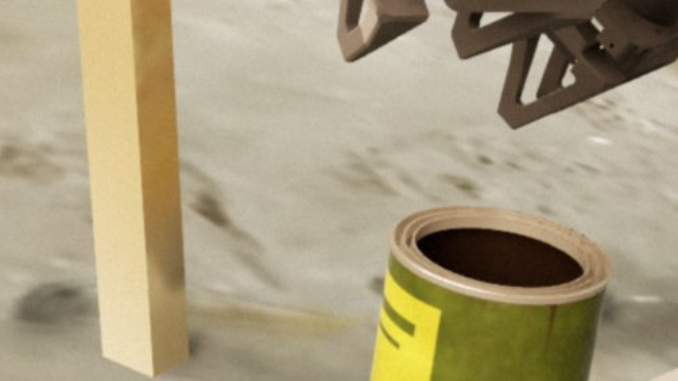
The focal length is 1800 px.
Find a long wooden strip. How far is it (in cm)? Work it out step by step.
Location: (146, 193)
Endpoints: (86, 131), (176, 127)
Size in the image = √((176 − 86)² + (131 − 127)²) = 90 px
True size ≈ 4.3 cm
Depth = focal length × true size ÷ size in the image = 1800 × 4.3 ÷ 90 = 86.0 cm
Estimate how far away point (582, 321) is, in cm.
79.0
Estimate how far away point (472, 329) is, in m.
0.774
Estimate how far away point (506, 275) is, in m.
0.871
